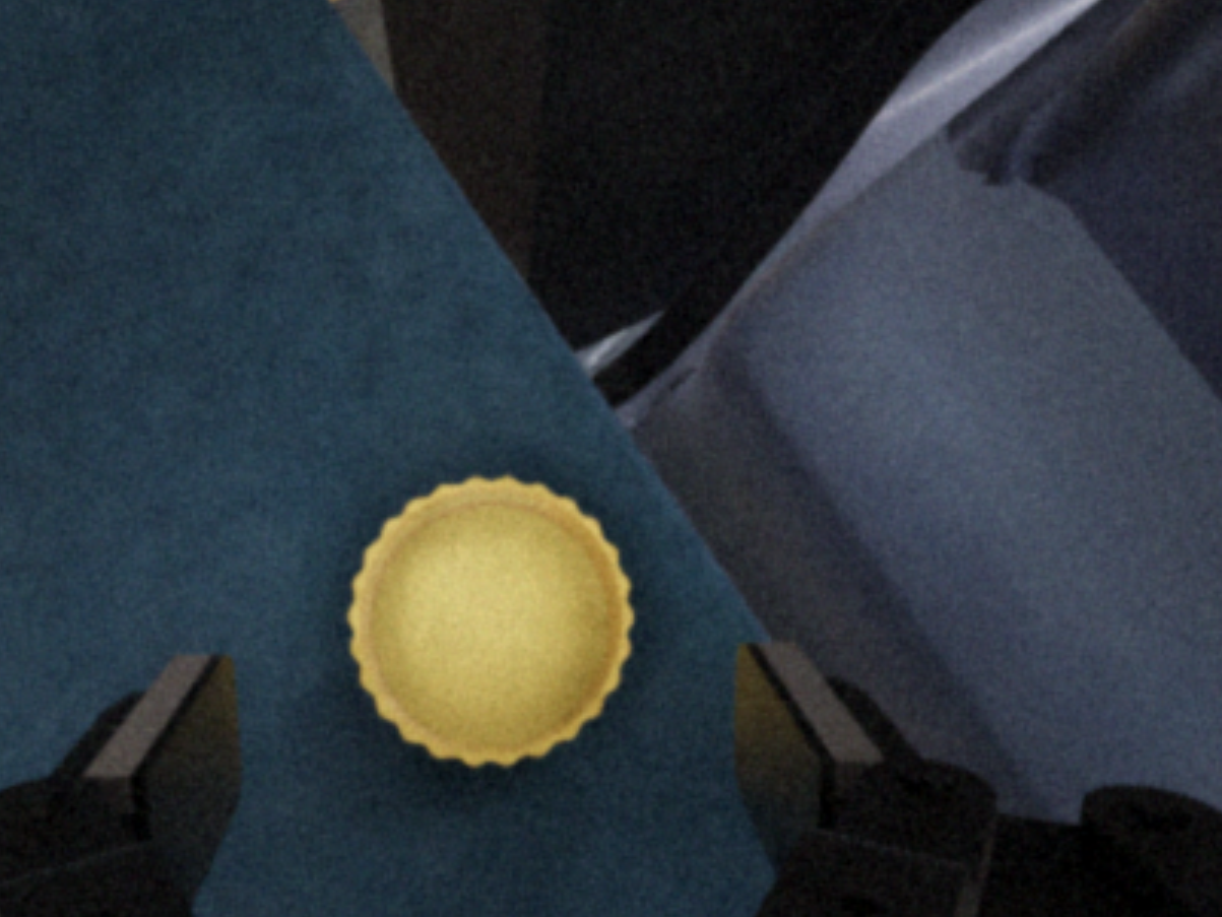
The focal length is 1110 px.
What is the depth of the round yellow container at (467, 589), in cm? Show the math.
True size ≈ 4.6 cm
Edges: (350, 621), (633, 621)
Apparent size = 633 − 350 = 283 px
Distance = focal length × true size ÷ apparent size = 1110 × 4.6 ÷ 283 = 18.0 cm
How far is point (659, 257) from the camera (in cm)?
50.0
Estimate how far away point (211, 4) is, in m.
0.226
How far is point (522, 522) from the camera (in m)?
0.199
